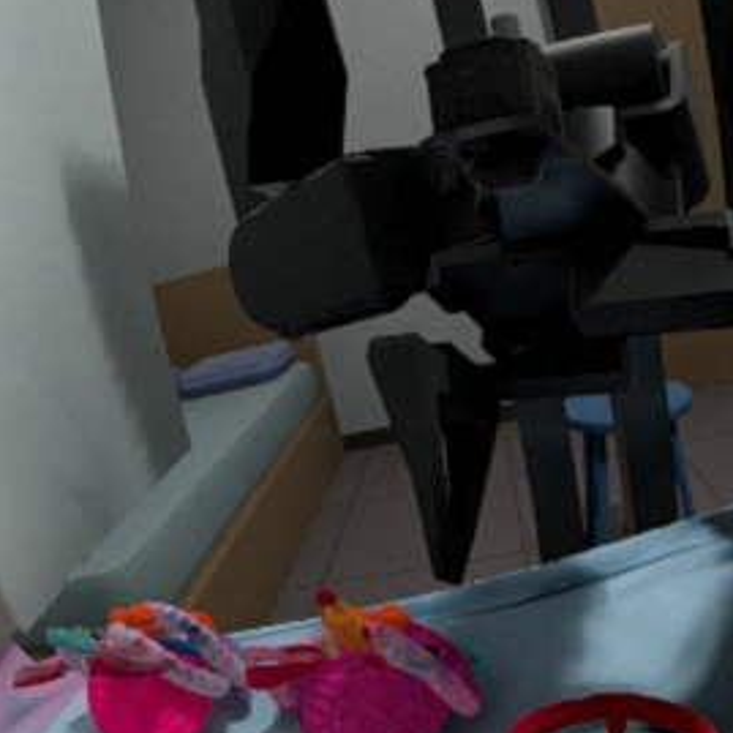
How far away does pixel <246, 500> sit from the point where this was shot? 208.6 cm
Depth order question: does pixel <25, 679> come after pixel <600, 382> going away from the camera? yes
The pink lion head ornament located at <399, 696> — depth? 28.1 cm
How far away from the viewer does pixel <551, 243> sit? 21.1 cm
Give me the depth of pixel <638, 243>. 19.5 cm
